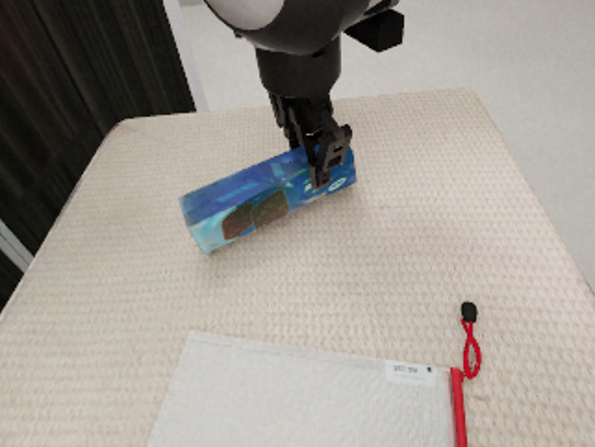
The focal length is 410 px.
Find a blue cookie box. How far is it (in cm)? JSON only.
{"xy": [210, 212], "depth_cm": 41.2}
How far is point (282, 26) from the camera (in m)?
0.178
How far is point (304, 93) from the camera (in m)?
0.350
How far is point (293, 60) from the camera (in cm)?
32.9
